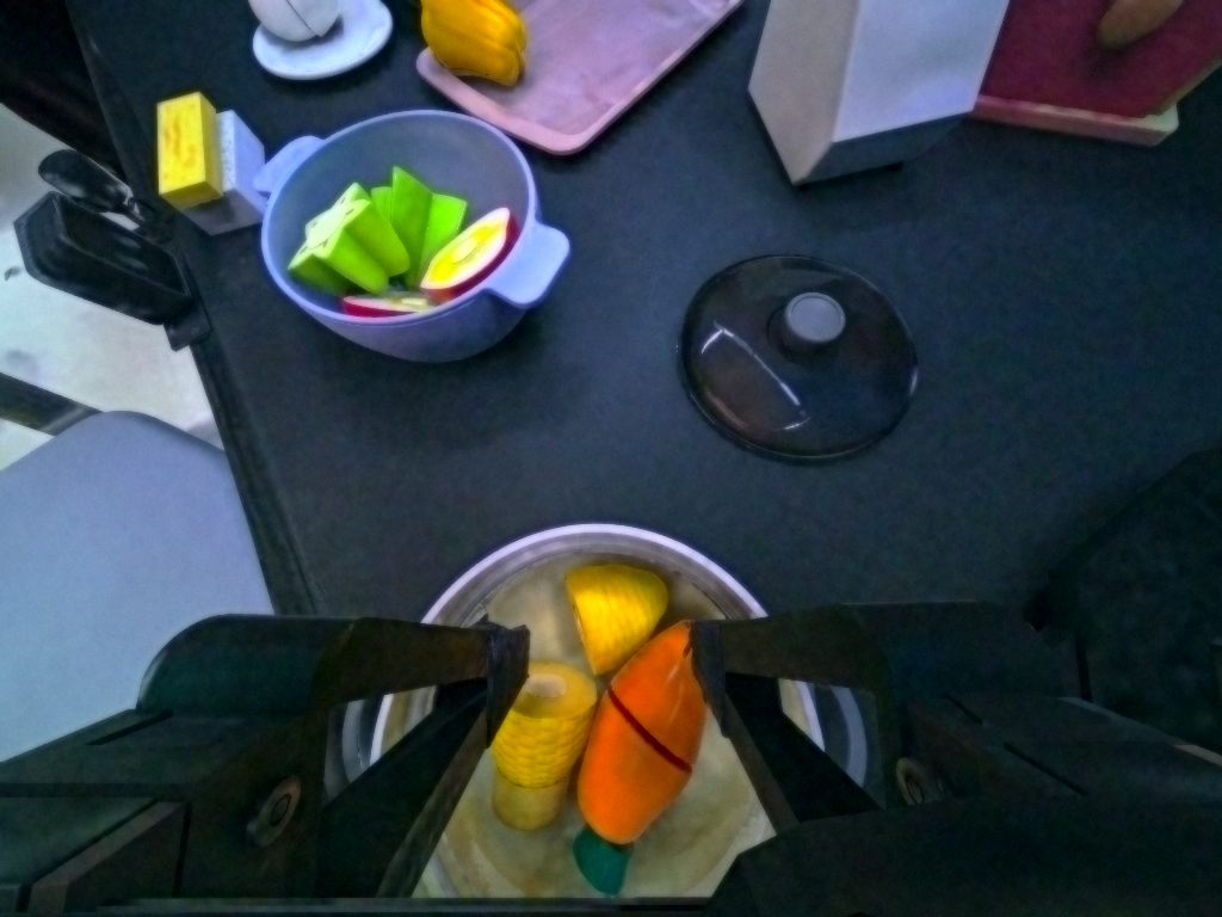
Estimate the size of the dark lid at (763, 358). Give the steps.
Physical span ≈ 11.7 cm
Endpoints: (677, 358), (917, 358)
Span in the image = 917 - 677 = 240 px
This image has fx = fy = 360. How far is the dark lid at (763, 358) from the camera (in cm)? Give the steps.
Distance = focal length * physical span / span in the image = 360 * 11.7 / 240 = 17.6 cm
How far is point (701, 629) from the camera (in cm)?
9.5
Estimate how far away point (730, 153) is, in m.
0.231
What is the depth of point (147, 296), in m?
0.193
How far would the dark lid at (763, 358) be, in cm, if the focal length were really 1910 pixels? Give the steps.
Distance = focal length * physical span / span in the image = 1910 * 11.7 / 240 = 93.1 cm
